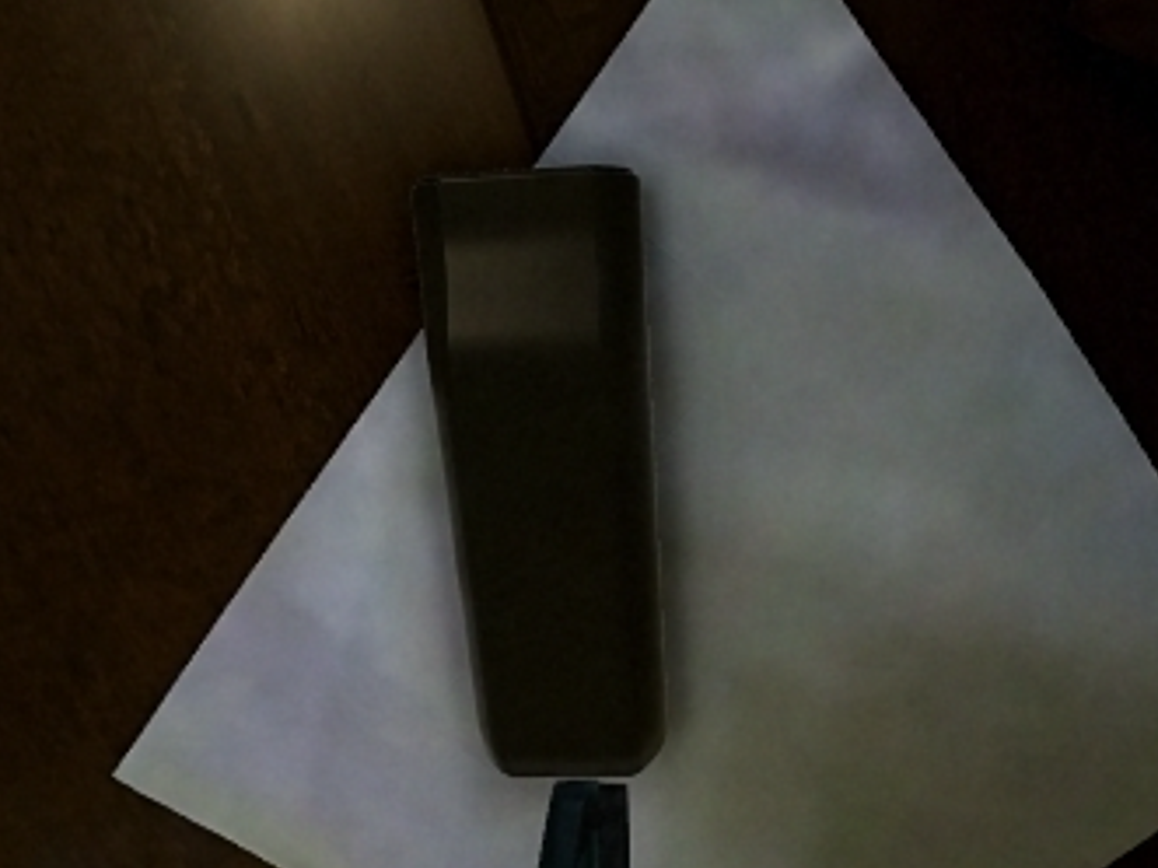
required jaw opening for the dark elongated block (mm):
50
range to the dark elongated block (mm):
136
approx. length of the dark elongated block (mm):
153
